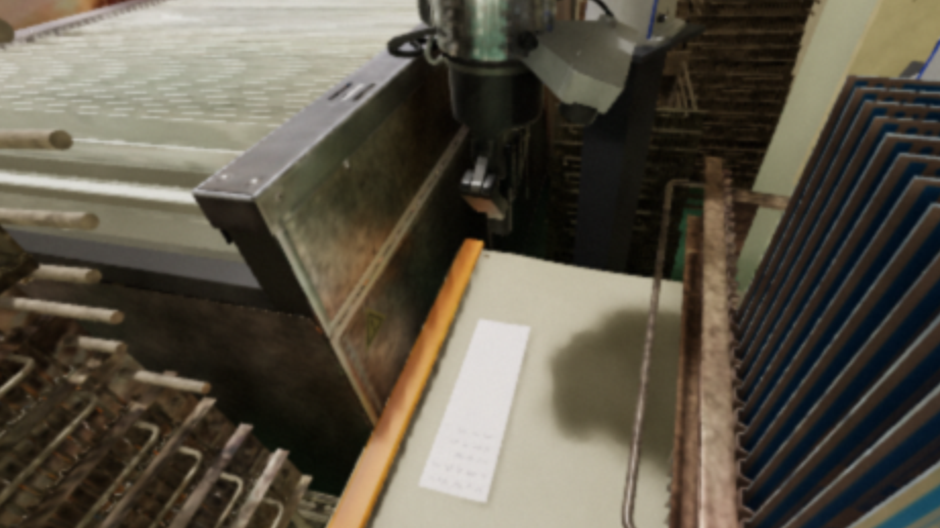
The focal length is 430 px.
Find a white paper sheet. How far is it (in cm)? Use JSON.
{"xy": [482, 416], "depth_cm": 47.4}
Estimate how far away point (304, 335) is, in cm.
45.9
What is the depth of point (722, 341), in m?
0.270
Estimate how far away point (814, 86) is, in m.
1.244
